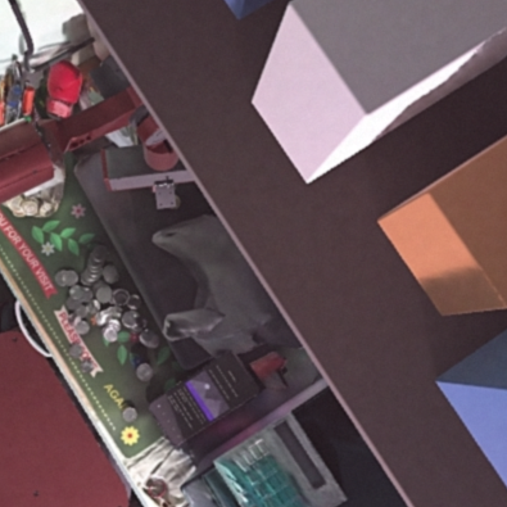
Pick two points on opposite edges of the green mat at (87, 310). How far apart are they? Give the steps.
True size ~ 15.9 cm
Opposite edges: (49, 336), (134, 281)
Apparent size = sqrt((134 - 49)**2 + (336 - 281)**2) = 101 px
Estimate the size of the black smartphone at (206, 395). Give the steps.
True size ~ 16.3 cm
Opposite edges: (160, 426), (247, 369)
Apparent size = sqrt((247 - 160)**2 + (426 - 369)**2) = 104 px
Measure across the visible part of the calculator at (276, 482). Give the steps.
True size ~ 12.2 cm
Opposite edges: (241, 505), (319, 455)
Apparent size = sqrt((319 - 241)**2 + (505 - 455)**2) = 93 px
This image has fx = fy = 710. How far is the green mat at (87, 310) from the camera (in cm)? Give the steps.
Distance from the camera = focal length * true size / apparent size = 710 * 15.9 / 101 = 111.8 cm
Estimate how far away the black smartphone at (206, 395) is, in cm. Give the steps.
Distance from the camera = focal length * true size / apparent size = 710 * 16.3 / 104 = 111.3 cm
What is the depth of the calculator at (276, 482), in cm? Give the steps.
Distance from the camera = focal length * true size / apparent size = 710 * 12.2 / 93 = 93.1 cm
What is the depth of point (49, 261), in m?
1.151
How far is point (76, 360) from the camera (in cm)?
112.9
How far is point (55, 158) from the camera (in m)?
0.784
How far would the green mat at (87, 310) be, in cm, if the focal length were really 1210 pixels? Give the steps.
Distance from the camera = focal length * true size / apparent size = 1210 * 15.9 / 101 = 190.5 cm
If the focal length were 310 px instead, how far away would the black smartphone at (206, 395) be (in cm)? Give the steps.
Distance from the camera = focal length * true size / apparent size = 310 * 16.3 / 104 = 48.6 cm
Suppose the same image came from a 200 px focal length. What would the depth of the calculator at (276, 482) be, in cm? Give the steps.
Distance from the camera = focal length * true size / apparent size = 200 * 12.2 / 93 = 26.2 cm
